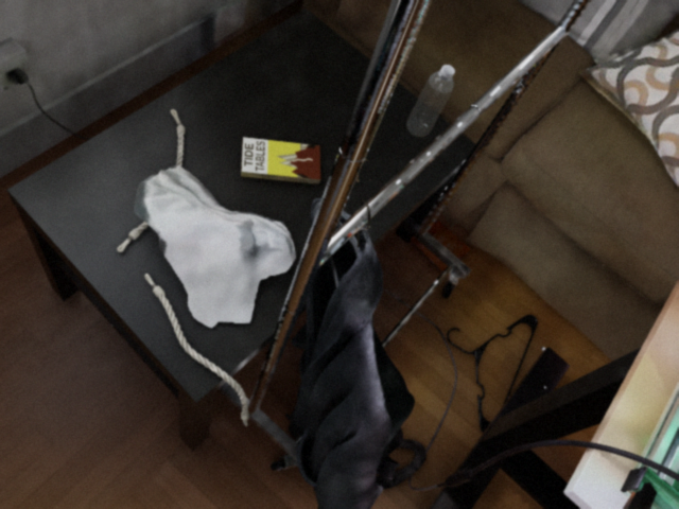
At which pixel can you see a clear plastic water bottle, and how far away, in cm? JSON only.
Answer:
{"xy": [431, 109], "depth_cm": 134.6}

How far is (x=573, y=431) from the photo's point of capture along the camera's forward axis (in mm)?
1199

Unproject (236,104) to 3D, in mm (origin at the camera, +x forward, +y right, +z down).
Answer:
(1358, -233, -339)

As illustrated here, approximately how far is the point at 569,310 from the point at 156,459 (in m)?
1.217

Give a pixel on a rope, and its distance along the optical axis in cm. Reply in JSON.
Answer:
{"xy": [224, 376], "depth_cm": 105.8}

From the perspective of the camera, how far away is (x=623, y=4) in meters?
1.633

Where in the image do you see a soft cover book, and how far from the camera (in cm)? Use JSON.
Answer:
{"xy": [291, 168], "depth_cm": 128.8}

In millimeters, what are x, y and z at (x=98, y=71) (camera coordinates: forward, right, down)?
(1673, -671, -509)

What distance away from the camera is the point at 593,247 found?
5.016 ft

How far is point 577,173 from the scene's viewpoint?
150.3 cm

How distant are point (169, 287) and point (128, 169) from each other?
27.7 centimetres

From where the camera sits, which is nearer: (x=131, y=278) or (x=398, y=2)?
(x=398, y=2)

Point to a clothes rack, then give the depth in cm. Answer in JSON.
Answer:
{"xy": [382, 64], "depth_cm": 43.8}

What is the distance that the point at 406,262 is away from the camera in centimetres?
180.6

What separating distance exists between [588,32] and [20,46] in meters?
1.484

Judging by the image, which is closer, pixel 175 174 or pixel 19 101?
pixel 175 174

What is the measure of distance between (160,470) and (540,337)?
111.6 centimetres

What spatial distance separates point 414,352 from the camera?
1674mm

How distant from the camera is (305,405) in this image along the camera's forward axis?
48.94 inches

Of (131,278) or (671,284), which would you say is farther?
(671,284)

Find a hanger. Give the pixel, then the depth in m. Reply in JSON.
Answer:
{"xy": [476, 352], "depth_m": 1.712}

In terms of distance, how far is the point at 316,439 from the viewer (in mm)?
1036
